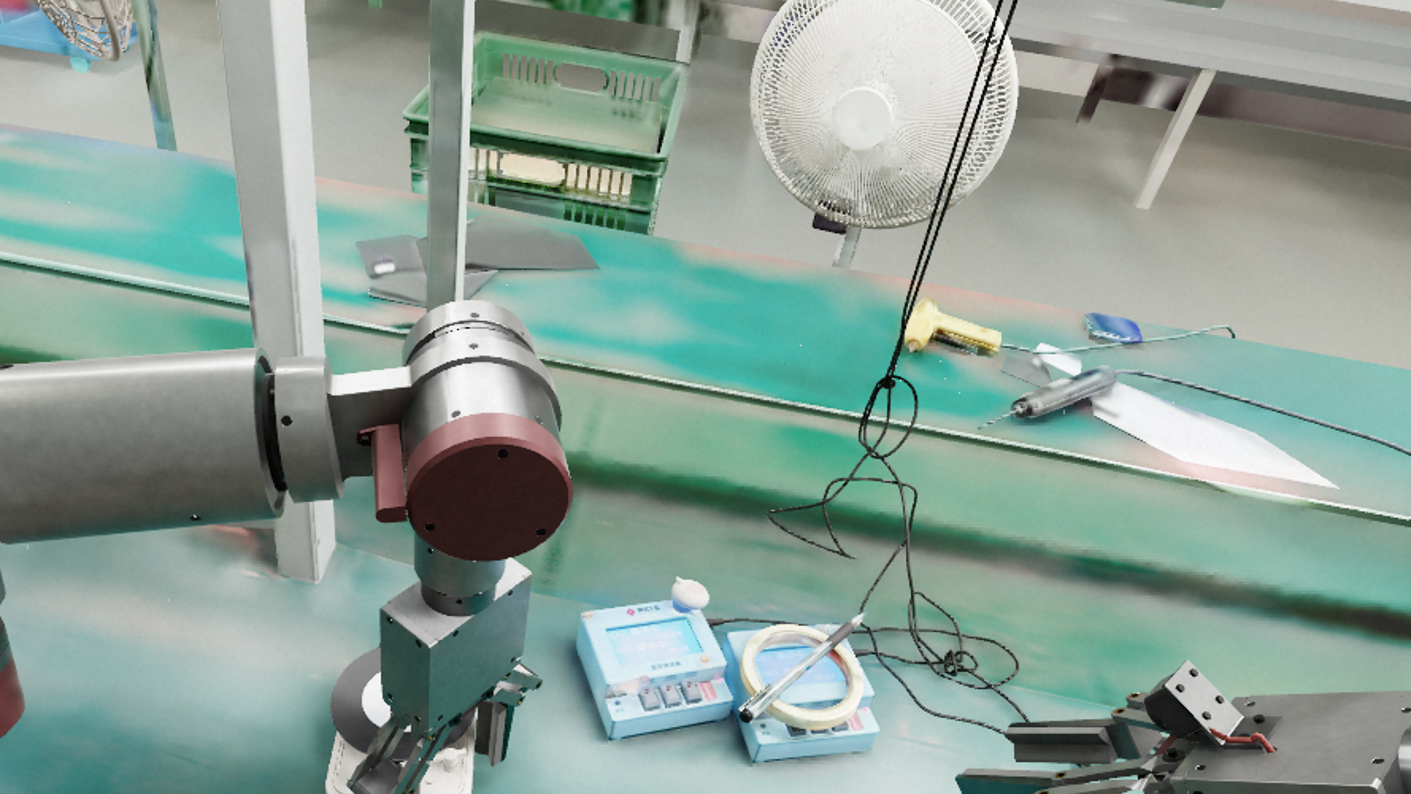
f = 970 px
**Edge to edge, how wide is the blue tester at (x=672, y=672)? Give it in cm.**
10.9

